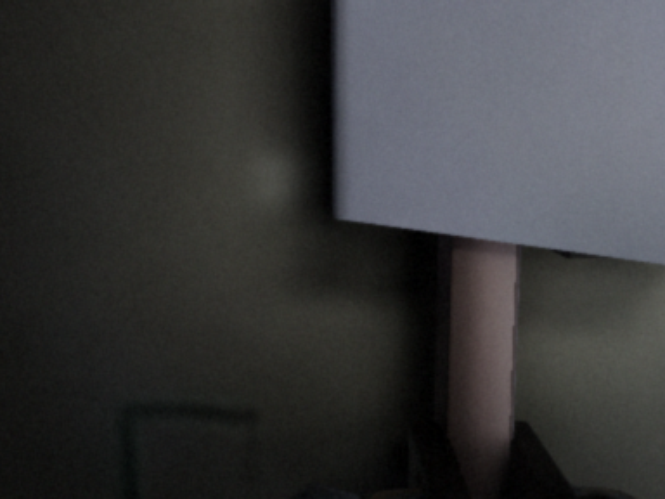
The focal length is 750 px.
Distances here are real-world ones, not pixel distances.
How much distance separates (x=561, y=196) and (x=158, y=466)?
107mm

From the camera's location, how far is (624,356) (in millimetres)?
169

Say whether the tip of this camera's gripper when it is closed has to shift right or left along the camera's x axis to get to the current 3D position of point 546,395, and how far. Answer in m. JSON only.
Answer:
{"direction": "right", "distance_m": 0.019}

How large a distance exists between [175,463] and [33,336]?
0.043 meters

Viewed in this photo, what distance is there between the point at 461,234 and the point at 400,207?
1.3 cm

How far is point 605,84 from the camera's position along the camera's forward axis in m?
0.136

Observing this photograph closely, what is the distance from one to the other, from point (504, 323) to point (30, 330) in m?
0.103

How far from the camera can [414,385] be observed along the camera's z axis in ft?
0.557

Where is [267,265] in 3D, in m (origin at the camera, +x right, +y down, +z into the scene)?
(-0.014, 0.004, 0.165)

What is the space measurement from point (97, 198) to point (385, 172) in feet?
0.215

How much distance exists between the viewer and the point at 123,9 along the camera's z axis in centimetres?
15.7

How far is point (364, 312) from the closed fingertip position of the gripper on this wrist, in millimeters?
40

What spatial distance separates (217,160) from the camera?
0.162 m

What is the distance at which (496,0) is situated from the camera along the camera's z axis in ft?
0.439

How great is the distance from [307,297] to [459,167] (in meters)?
0.048

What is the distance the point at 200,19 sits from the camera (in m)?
0.157

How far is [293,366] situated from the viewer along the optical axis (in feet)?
0.553

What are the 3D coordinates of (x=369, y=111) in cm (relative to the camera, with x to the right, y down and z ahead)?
(0.7, -2.5, 13.6)

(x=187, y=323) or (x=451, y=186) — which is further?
(x=187, y=323)

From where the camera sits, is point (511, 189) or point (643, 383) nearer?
point (511, 189)

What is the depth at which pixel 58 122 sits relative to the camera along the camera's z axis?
160mm

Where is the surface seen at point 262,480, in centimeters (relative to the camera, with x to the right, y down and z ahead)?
(-1.6, 5.3, 17.2)

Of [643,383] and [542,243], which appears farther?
[643,383]

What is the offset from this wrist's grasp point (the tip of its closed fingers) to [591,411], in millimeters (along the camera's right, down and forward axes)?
(30, -10, 7)
